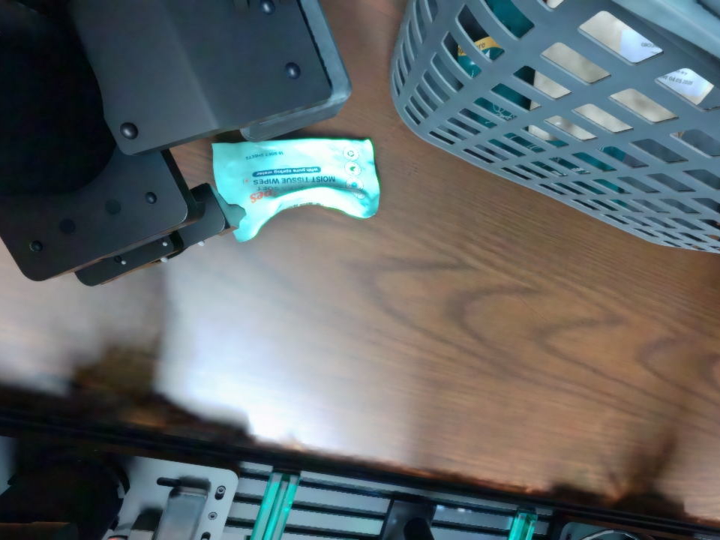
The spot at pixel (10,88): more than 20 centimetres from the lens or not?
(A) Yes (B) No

(B) No

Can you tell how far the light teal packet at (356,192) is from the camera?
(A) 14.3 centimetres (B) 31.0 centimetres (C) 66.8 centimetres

(B) 31.0 centimetres

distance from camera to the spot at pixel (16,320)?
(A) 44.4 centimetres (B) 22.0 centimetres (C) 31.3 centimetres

(C) 31.3 centimetres

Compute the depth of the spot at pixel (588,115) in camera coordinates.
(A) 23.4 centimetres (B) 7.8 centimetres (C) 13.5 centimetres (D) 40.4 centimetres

(A) 23.4 centimetres

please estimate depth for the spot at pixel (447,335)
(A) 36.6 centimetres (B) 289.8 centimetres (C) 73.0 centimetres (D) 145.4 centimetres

(A) 36.6 centimetres

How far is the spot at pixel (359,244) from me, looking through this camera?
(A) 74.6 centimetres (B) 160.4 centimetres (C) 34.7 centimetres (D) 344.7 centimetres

(C) 34.7 centimetres

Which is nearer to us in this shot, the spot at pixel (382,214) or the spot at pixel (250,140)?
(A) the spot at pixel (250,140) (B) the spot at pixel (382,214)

(A) the spot at pixel (250,140)

